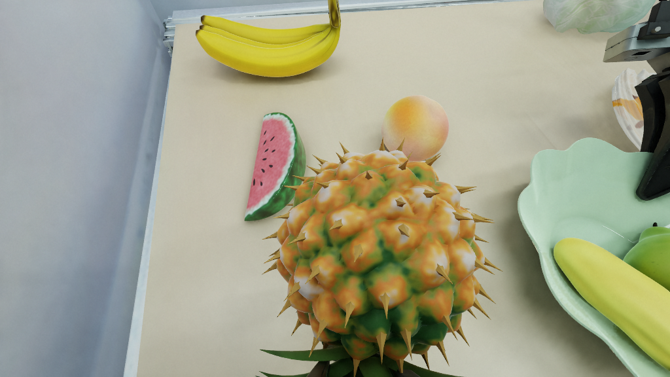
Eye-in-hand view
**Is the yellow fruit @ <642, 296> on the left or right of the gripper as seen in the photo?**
I'd say right.

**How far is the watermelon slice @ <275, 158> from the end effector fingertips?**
I'd put it at 0.228 m.

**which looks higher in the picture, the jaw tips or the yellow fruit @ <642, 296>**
The yellow fruit @ <642, 296> is higher in the picture.

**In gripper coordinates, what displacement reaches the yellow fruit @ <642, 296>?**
Shift 0.227 m right, 0.050 m down and 0.081 m forward.

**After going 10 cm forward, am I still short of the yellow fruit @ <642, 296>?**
no

